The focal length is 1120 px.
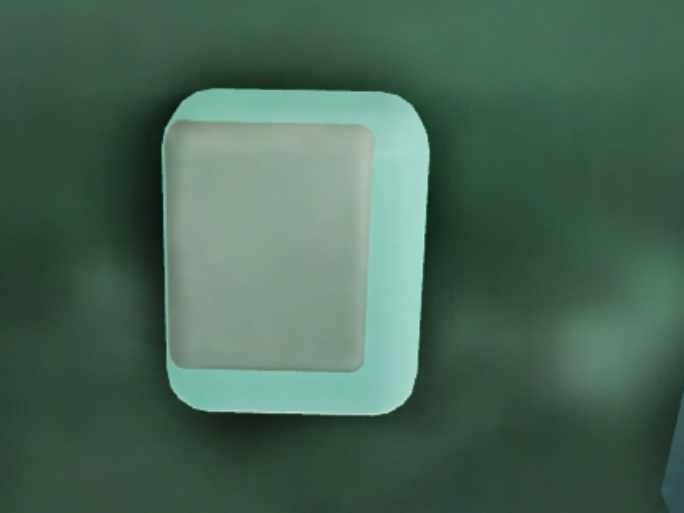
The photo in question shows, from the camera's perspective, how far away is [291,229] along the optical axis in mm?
82

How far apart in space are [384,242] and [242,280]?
1.1 centimetres

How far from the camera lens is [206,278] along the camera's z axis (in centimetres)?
8.3

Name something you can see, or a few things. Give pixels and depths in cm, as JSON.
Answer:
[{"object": "pale green block", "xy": [250, 224], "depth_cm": 8.2}]

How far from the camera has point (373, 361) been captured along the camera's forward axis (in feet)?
0.282

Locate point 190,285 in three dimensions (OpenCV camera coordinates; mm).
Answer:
(-11, 2, 83)

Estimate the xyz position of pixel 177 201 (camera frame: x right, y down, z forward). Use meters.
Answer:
(-0.012, -0.004, 0.081)

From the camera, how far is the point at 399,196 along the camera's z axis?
82 millimetres

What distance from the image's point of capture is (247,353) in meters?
0.085

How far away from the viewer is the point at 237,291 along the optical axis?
0.083m

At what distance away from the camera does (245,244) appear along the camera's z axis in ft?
0.269

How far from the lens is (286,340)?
8.5 cm
